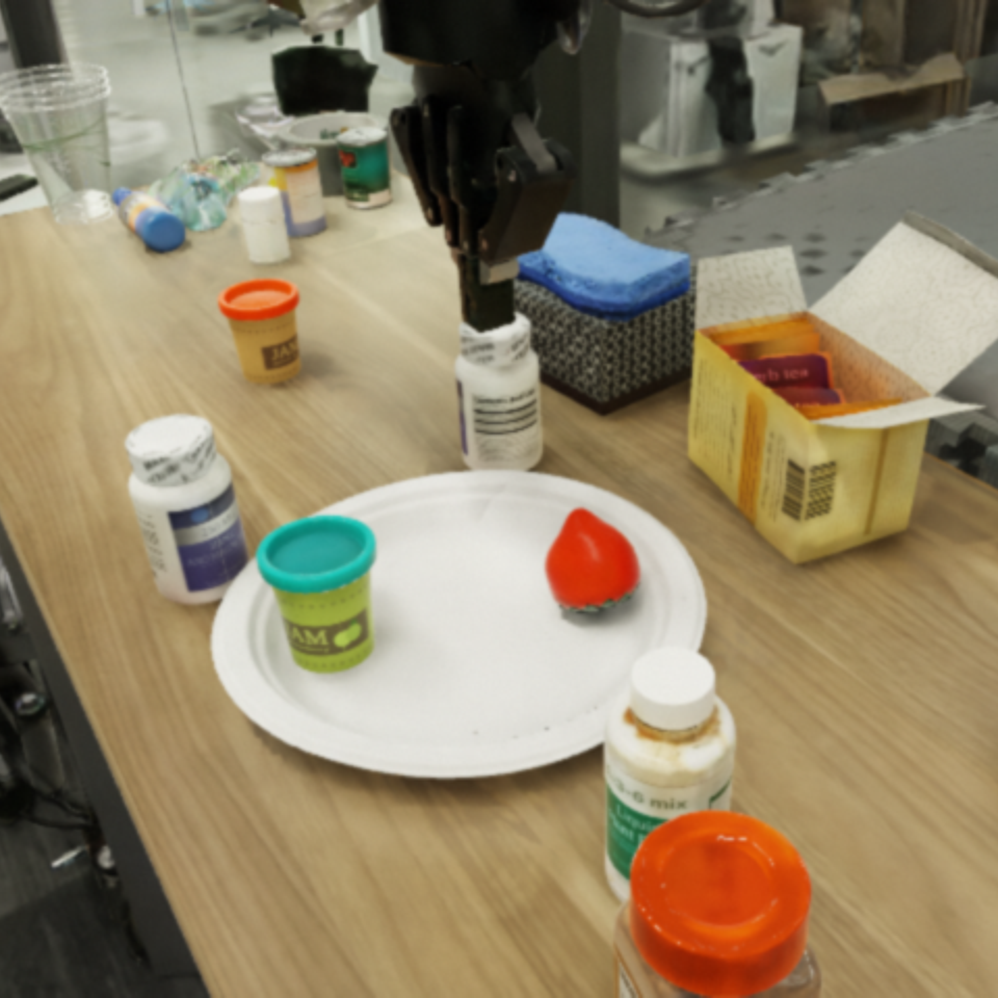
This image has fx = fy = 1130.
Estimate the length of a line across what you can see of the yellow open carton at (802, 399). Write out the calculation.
Actual size: about 18.5 cm
Endpoints: (738, 508), (914, 212)
Apparent size = sqrt((914 - 738)^2 + (508 - 212)^2) = 344 px
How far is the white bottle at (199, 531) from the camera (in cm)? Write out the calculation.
Actual size: about 4.5 cm
Endpoints: (145, 544), (241, 521)
Apparent size = sqrt((241 - 145)^2 + (544 - 521)^2) = 99 px
Distance from the camera = focal length * actual size / apparent size = 1130 * 4.5 / 99 = 51.4 cm
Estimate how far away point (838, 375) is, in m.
0.60
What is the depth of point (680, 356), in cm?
70.6
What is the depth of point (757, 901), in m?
0.27
